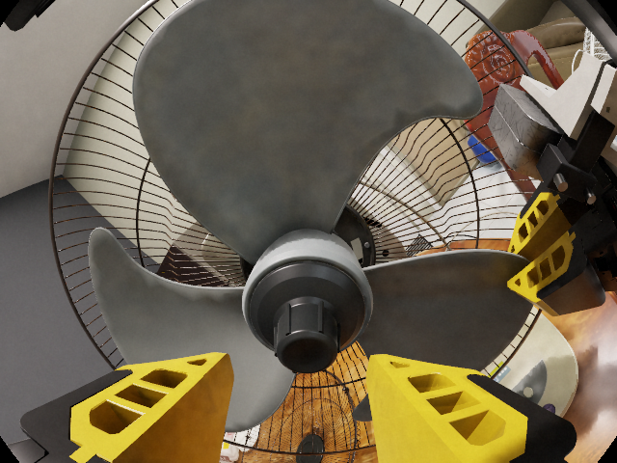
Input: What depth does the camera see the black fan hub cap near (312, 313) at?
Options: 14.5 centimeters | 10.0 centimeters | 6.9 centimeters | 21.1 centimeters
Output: 10.0 centimeters
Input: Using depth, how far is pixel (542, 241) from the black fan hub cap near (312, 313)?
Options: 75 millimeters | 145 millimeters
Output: 145 millimeters
